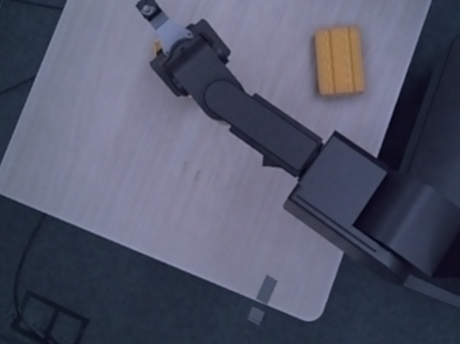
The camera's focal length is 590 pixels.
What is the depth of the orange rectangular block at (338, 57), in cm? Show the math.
True span ≈ 10.9 cm
Opposite edges: (336, 28), (342, 95)
Span in pixels = √((342 - 336)² + (95 - 28)²) = 67 px
Depth = focal length · true span / span in pixels = 590 · 10.9 / 67 = 96.0 cm
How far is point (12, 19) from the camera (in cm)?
177.4
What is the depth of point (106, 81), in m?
1.027
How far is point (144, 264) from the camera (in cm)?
159.5
